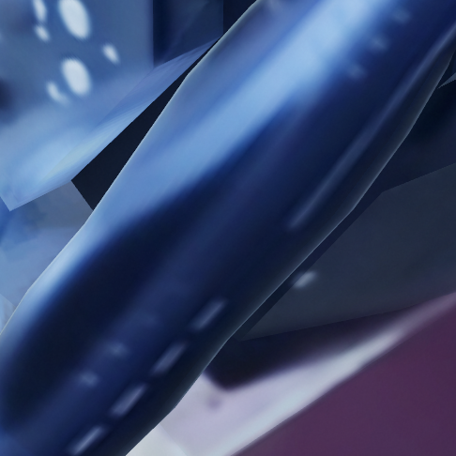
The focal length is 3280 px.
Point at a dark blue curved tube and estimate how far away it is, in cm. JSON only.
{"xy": [256, 112], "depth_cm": 52.1}
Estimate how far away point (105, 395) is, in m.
0.543
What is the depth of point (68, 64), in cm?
61.2
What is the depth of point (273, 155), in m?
0.522
